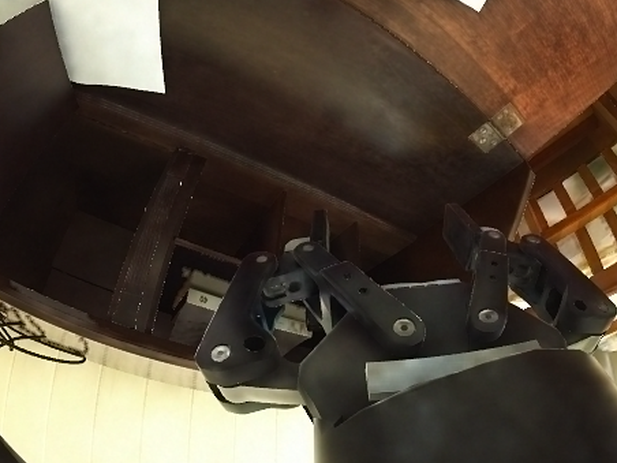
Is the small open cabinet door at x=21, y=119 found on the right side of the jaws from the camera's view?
nope
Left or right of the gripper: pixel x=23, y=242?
left
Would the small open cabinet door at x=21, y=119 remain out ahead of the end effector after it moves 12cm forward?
nope
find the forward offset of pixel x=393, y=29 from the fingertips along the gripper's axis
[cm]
14.1cm
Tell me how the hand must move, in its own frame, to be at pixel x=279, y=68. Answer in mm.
left: 80mm, up: 89mm and forward: 161mm
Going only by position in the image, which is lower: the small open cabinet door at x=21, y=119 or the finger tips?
the finger tips
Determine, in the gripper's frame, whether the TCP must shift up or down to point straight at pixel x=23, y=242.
down
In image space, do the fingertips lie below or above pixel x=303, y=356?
above
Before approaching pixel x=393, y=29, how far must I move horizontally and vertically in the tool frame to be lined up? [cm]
right: 3.0cm and up: 12.9cm
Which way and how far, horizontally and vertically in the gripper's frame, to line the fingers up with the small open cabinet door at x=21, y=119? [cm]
left: 34.0cm and up: 9.1cm
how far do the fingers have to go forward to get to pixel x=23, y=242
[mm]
59mm
